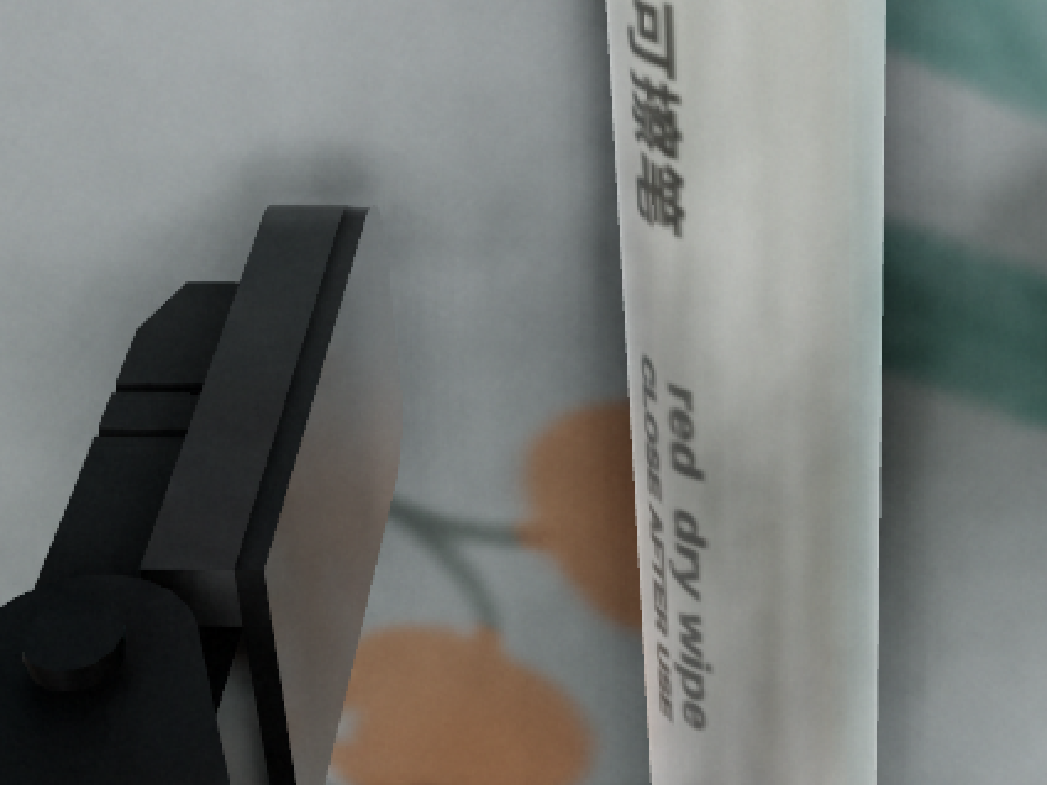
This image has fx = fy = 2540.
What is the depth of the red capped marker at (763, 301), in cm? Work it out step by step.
Actual span ≈ 1.7 cm
Edges: (625, 301), (881, 301)
Span in pixels = 881 − 625 = 256 px
Depth = focal length × actual span / span in pixels = 2540 × 1.7 / 256 = 16.9 cm
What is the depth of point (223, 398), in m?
0.146
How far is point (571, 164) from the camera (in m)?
0.177
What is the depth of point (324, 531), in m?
0.150
